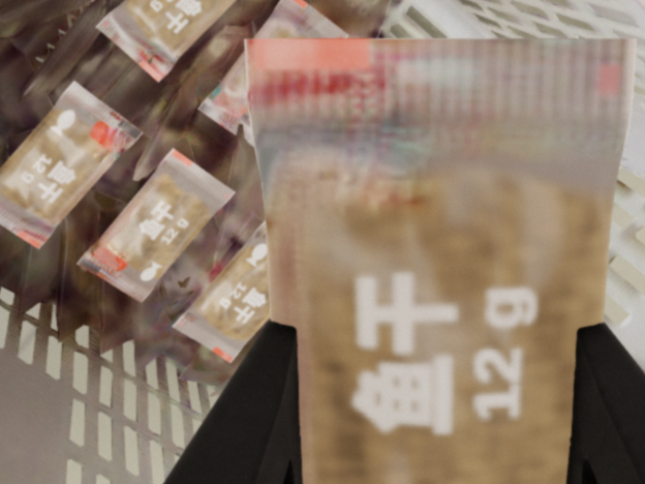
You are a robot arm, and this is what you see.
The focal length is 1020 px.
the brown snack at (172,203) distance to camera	0.49 metres
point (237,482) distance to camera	0.08 metres
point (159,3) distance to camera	0.46 metres
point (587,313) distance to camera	0.10 metres
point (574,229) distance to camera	0.10 metres
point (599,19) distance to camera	0.38 metres
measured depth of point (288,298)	0.11 metres
